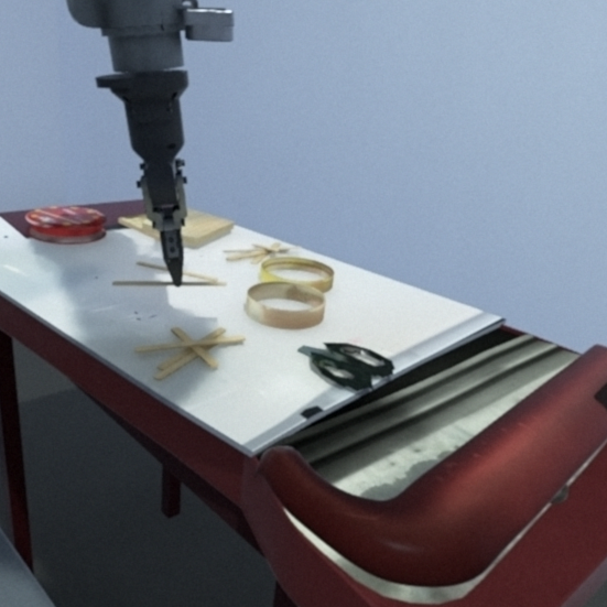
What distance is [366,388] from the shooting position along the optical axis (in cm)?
61.8

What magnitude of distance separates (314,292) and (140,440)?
0.263 metres

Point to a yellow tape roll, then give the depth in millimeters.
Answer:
[299,262], 898 millimeters

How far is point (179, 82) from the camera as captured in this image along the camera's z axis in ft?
1.892

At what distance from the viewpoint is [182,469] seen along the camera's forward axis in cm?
60.7

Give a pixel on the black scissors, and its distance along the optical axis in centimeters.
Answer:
(361, 368), 63.9 centimeters

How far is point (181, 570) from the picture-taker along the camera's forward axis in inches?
50.55

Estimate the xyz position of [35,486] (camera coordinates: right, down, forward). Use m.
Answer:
(-0.611, 0.418, 1.467)

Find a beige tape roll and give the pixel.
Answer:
(271, 289)

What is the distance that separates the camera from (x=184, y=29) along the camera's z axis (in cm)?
58.2

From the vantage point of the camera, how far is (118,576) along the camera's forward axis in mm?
1249

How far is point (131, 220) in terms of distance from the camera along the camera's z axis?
1007 mm

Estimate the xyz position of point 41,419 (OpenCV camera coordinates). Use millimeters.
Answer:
(-695, 308, 1716)

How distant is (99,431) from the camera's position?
1.696m

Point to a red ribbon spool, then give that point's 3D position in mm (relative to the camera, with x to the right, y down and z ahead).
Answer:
[50,218], at (-349, -114, 914)
